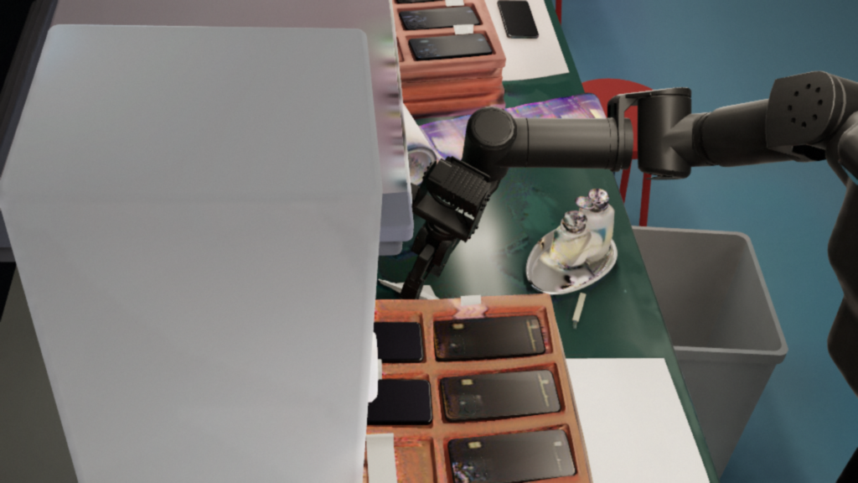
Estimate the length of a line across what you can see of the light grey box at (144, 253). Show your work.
Physical size ≈ 21.2 cm
Endpoints: (13, 253), (378, 253)
Apparent size = 378 - 13 = 365 px
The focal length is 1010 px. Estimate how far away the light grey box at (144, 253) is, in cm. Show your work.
Depth = focal length * physical size / apparent size = 1010 * 21.2 / 365 = 58.7 cm
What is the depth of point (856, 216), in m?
1.117
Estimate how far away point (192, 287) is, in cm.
61.6
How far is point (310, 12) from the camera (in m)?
1.134
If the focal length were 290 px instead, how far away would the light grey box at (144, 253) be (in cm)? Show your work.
Depth = focal length * physical size / apparent size = 290 * 21.2 / 365 = 16.8 cm
